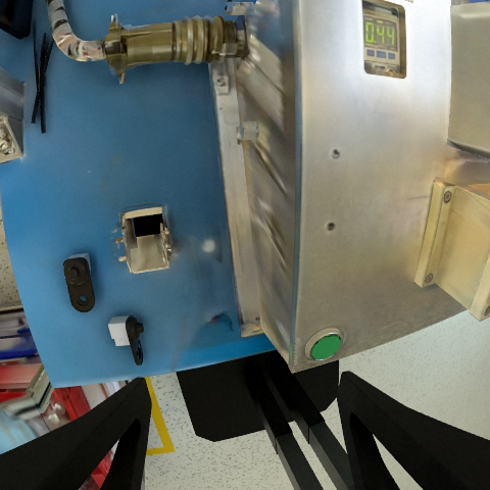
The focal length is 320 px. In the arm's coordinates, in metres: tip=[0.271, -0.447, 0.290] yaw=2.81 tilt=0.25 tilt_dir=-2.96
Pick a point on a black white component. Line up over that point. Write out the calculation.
Black white component: at (119, 326)
Spot straight below the gripper: (193, 254)
Offset right in the image: about -0.078 m
Offset up in the image: about -0.061 m
Image right, in the arm's axes = (cos(yaw), sin(yaw)) = (cos(2.81), sin(2.81)) = (-0.946, 0.326)
Image up, in the arm's axes = (-sin(yaw), cos(yaw)) = (-0.326, -0.946)
Move = offset right * image right + offset up * image up = -0.078 * (-0.946, 0.326) + (-0.061) * (-0.326, -0.946) = (0.094, 0.032) m
Goal = tip + move = (0.271, -0.447) + (0.094, 0.032) = (0.365, -0.415) m
Length of the move = sqrt(0.094^2 + 0.032^2) = 0.099 m
Lined up before moving (within 0.02 m)? 0.099 >= 0.02, so no
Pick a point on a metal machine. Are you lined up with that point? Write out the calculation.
Metal machine: at (460, 245)
Spot straight below the gripper: (193, 254)
Offset right in the image: about 0.168 m
Offset up in the image: about 0.029 m
Image right, in the arm's axes = (cos(yaw), sin(yaw)) = (cos(2.81), sin(2.81)) = (-0.946, 0.326)
Image up, in the arm's axes = (-sin(yaw), cos(yaw)) = (-0.326, -0.946)
Move = offset right * image right + offset up * image up = 0.168 * (-0.946, 0.326) + 0.029 * (-0.326, -0.946) = (-0.168, 0.027) m
Goal = tip + move = (0.271, -0.447) + (-0.168, 0.027) = (0.103, -0.420) m
Length of the move = sqrt((-0.168)^2 + 0.027^2) = 0.170 m
Lined up (within 0.02 m)? 0.170 >= 0.02, so no
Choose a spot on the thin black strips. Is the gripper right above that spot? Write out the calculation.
Thin black strips: at (41, 108)
Spot straight below the gripper: (193, 254)
Offset right in the image: about -0.144 m
Offset up in the image: about 0.151 m
Image right, in the arm's axes = (cos(yaw), sin(yaw)) = (cos(2.81), sin(2.81)) = (-0.946, 0.326)
Image up, in the arm's axes = (-sin(yaw), cos(yaw)) = (-0.326, -0.946)
Move = offset right * image right + offset up * image up = -0.144 * (-0.946, 0.326) + 0.151 * (-0.326, -0.946) = (0.087, -0.190) m
Goal = tip + move = (0.271, -0.447) + (0.087, -0.190) = (0.358, -0.637) m
Length of the move = sqrt(0.087^2 + (-0.190)^2) = 0.209 m
Lined up (within 0.02 m)? 0.209 >= 0.02, so no
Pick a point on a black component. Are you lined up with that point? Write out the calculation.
Black component: at (80, 277)
Spot straight below the gripper: (193, 254)
Offset right in the image: about -0.107 m
Offset up in the image: about -0.007 m
Image right, in the arm's axes = (cos(yaw), sin(yaw)) = (cos(2.81), sin(2.81)) = (-0.946, 0.326)
Image up, in the arm's axes = (-sin(yaw), cos(yaw)) = (-0.326, -0.946)
Move = offset right * image right + offset up * image up = -0.107 * (-0.946, 0.326) + (-0.007) * (-0.326, -0.946) = (0.104, -0.028) m
Goal = tip + move = (0.271, -0.447) + (0.104, -0.028) = (0.375, -0.475) m
Length of the move = sqrt(0.104^2 + (-0.028)^2) = 0.108 m
Lined up (within 0.02 m)? 0.108 >= 0.02, so no
